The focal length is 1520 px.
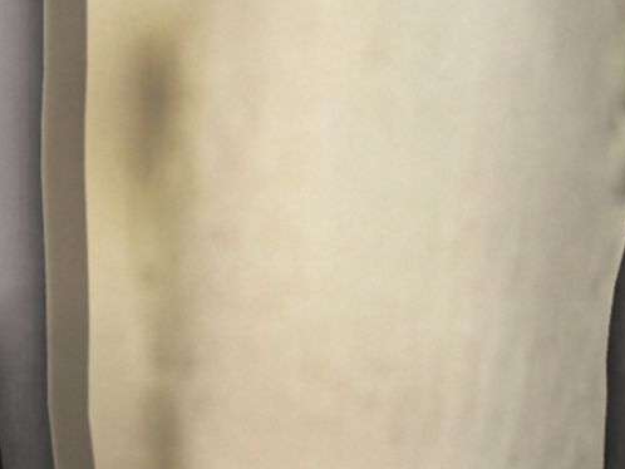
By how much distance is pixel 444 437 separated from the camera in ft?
0.295

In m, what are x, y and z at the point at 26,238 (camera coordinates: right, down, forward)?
(-0.020, 0.000, 0.109)

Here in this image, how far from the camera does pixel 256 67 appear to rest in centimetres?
8.7

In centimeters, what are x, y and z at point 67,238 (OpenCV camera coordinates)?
(-1.5, 0.0, 9.5)

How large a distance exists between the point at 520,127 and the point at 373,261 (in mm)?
12

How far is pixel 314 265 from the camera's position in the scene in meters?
0.087

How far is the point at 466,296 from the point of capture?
0.294ft

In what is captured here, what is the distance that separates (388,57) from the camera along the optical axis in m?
0.087

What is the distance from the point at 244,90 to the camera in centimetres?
8.7

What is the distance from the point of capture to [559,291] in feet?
0.308

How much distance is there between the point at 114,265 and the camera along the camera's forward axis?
0.301 feet

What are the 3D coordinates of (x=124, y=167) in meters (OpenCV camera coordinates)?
(-0.011, -0.004, 0.091)

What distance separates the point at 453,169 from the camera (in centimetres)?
8.8

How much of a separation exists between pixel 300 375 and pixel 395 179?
13mm
